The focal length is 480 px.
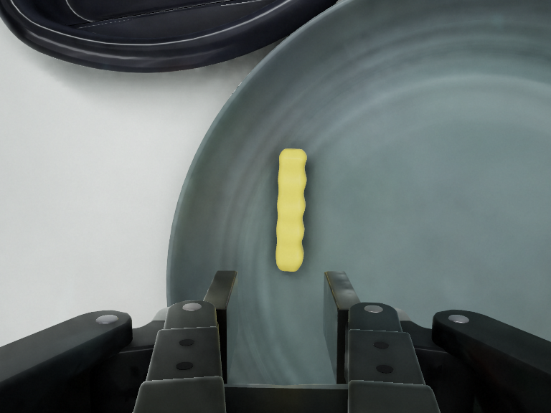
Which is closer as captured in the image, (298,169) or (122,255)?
(298,169)

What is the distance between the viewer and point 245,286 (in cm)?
21.9

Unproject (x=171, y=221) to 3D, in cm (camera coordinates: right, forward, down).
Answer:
(-5.0, 23.0, 0.7)

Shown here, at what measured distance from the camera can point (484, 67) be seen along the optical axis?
19.5 centimetres

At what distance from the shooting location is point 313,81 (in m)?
0.196

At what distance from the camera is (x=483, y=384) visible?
9.3 cm

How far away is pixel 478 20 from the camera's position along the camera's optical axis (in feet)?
0.610

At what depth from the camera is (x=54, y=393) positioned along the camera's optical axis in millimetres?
87

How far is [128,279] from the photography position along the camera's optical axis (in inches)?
9.32

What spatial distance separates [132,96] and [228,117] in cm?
6.4

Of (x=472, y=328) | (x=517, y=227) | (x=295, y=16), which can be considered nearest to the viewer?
(x=472, y=328)

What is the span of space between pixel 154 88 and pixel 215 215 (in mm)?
68

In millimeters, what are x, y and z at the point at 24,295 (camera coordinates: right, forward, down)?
(-128, 245, 46)

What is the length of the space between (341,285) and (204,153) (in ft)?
0.262

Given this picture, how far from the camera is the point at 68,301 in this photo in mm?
242

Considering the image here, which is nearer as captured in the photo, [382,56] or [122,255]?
[382,56]

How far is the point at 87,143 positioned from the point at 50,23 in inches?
2.23
